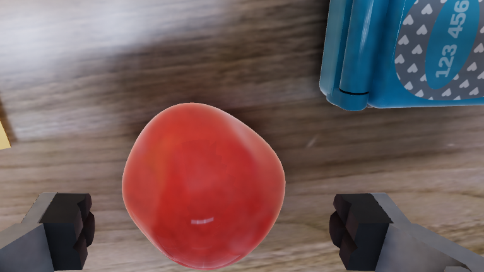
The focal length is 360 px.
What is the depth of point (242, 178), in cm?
10.8
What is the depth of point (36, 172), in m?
0.17
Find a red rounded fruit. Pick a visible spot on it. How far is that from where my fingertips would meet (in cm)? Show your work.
Where the fingertips would meet: at (212, 207), depth ~ 12.1 cm
Red rounded fruit: at (184, 199), depth ~ 10.7 cm
Ahead = object depth - fingertip depth = 10.7 - 12.1 = -1.4 cm
Right of the fingertips ~ -0.9 cm
Down from the fingertips ~ -0.5 cm
Total distance = sqrt(ahead**2 + right**2 + down**2) = sqrt((-1.4)**2 + (-0.9)**2 + (-0.5)**2) = 1.7 cm
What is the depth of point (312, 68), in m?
0.14
